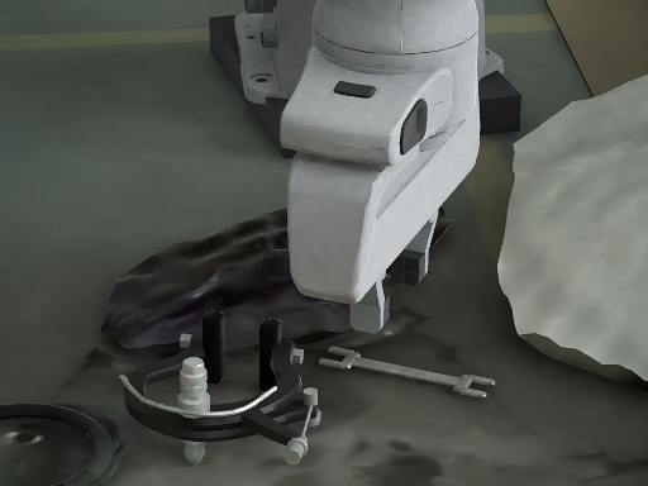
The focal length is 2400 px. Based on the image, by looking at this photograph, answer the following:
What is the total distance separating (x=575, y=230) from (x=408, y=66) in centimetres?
20.9

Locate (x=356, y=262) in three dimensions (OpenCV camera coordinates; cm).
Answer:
(1.6, 1.0, 122.7)

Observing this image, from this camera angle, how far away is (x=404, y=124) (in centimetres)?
121.6

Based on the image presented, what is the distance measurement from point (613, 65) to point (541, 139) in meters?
0.246

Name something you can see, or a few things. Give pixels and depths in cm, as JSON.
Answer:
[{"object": "silver open-ended wrench", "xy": [351, 362], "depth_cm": 136.8}, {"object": "black horseshoe-shaped clamp", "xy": [280, 357], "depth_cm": 131.9}]

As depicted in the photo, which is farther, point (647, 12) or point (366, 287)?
point (647, 12)

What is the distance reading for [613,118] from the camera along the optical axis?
1.523 m

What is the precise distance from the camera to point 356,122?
3.982 ft

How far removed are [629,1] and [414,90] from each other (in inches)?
27.51

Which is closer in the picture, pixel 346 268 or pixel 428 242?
pixel 346 268

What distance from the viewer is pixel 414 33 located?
4.043 ft

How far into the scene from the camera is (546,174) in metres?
1.470

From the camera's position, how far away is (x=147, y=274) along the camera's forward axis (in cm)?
144.4

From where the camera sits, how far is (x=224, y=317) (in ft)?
4.536

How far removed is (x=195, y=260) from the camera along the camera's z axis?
1442 mm

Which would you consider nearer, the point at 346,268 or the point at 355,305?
the point at 346,268

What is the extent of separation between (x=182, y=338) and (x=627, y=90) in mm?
390

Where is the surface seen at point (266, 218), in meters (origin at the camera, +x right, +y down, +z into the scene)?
(-0.036, -0.015, 1.483)
